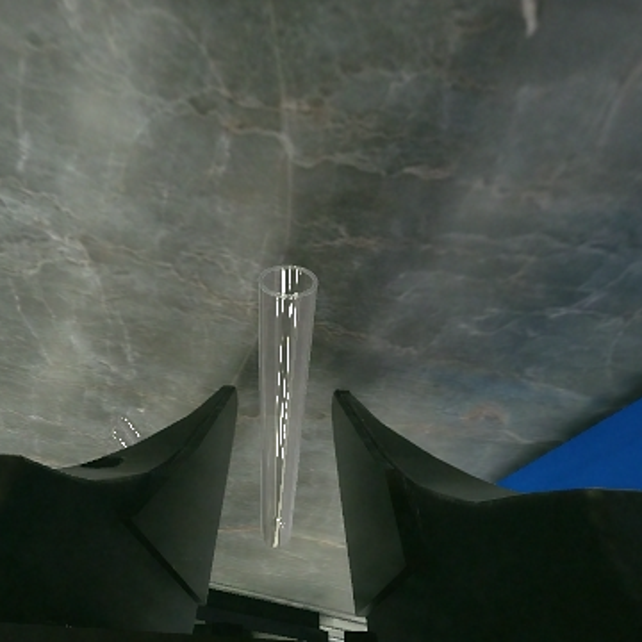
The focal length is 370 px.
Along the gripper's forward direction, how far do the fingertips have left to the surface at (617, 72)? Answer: 0.022 m from the fingertips.
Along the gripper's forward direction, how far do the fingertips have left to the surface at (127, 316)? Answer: 0.011 m from the fingertips.
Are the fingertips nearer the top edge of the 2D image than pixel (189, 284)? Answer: No.
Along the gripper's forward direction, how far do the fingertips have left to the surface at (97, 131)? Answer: 0.020 m from the fingertips.
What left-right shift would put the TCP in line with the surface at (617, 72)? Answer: I'd say 0.074 m right.
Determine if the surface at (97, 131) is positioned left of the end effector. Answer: yes
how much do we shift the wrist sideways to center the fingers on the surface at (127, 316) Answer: 0.059 m left or so.
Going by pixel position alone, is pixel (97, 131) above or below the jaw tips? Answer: Pixel (97, 131) appears above the jaw tips in the photo.
